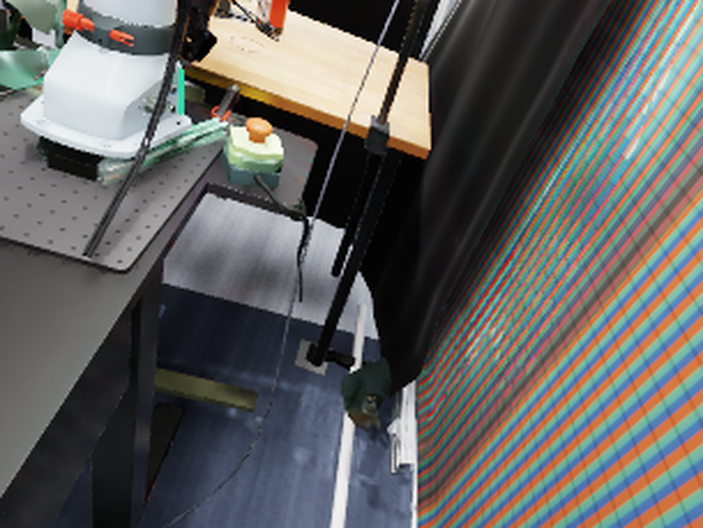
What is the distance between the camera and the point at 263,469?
55.93 inches

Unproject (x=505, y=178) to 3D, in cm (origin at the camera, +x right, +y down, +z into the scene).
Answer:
(35.8, -18.7, 114.5)

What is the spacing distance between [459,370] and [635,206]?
0.643 meters

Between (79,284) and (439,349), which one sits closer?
(79,284)

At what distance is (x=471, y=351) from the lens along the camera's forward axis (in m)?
1.251

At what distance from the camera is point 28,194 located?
0.717 metres

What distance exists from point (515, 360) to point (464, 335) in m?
0.312

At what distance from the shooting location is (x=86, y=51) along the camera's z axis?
735mm

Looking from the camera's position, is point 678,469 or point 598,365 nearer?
point 678,469

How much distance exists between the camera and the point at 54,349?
571mm

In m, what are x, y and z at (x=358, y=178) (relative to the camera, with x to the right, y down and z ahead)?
(0.056, -0.343, 2.199)

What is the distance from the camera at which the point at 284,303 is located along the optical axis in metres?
1.918

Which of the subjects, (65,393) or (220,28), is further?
(220,28)

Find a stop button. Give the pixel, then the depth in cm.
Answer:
(259, 153), 85.5 cm

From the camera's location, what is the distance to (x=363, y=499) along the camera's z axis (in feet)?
4.650

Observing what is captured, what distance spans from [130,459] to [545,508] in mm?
692

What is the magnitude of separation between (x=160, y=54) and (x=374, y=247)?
124.1cm

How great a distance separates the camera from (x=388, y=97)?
1129 millimetres
